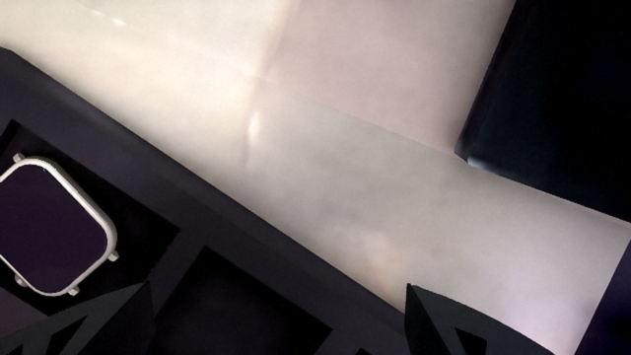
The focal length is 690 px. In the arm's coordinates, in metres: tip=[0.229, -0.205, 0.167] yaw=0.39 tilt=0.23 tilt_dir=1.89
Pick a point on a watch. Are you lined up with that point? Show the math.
Watch: at (67, 242)
Spot straight below the gripper: (291, 189)
Offset right in the image ≈ -0.076 m
Offset up in the image ≈ -0.012 m
Image right, in the arm's axes = (cos(yaw), sin(yaw)) = (cos(0.39), sin(0.39)) = (0.925, 0.380)
Image up, in the arm's axes = (-sin(yaw), cos(yaw)) = (-0.380, 0.925)
Move = offset right * image right + offset up * image up = -0.076 * (0.925, 0.380) + (-0.012) * (-0.380, 0.925) = (-0.066, -0.040) m
Goal = tip + move = (0.229, -0.205) + (-0.066, -0.040) = (0.163, -0.245) m
Length of the move = sqrt((-0.066)^2 + (-0.040)^2) = 0.077 m
Lined up (within 0.02 m)? 0.077 >= 0.02, so no
